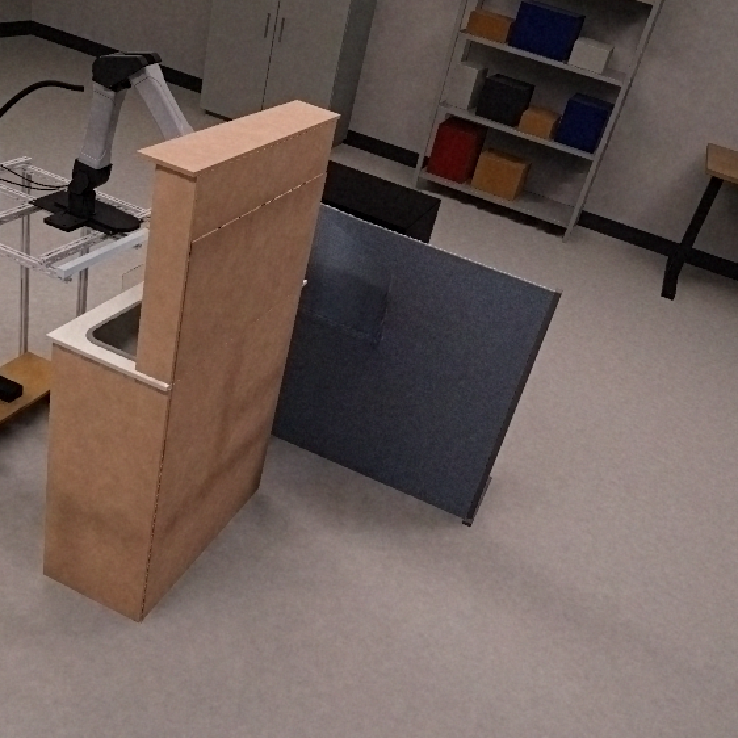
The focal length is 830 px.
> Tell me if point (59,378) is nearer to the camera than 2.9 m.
Yes.
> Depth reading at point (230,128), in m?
1.62 m.
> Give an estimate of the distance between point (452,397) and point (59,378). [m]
1.10 m.
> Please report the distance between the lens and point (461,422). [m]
2.38 m.
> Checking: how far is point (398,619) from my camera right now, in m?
2.14 m.
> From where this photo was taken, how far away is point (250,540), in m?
2.25 m.
